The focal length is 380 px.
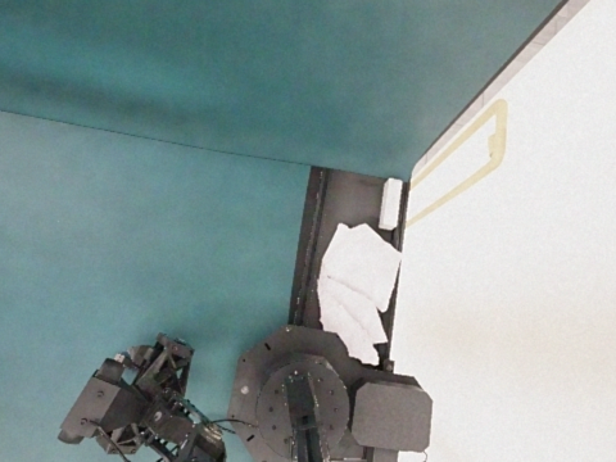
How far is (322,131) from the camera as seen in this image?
1.989ft

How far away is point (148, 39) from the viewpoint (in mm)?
468

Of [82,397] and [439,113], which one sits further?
[439,113]

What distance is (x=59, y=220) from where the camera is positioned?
0.637 metres

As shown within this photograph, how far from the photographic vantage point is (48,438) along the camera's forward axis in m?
0.569

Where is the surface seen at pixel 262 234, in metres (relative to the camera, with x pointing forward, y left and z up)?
(0.658, 0.078, -0.006)

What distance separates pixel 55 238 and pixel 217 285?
0.896ft

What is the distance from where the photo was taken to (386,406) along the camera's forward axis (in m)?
0.533

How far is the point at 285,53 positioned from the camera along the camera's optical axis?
1.459 ft

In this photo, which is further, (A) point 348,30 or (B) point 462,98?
(B) point 462,98

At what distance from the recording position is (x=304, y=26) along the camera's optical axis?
39.8cm

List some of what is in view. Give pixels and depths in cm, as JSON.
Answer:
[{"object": "white crumpled sheet", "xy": [344, 261], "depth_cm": 64.2}, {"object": "small white box", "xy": [394, 185], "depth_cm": 66.3}]

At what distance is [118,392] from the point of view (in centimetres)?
41.4

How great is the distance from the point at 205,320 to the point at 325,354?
203 millimetres

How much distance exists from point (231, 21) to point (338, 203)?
1.157 ft

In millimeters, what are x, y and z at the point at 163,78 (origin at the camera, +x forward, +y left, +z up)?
(548, 206, 218)

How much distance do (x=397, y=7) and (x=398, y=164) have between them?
32.3 centimetres

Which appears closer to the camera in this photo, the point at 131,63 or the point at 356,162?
the point at 131,63
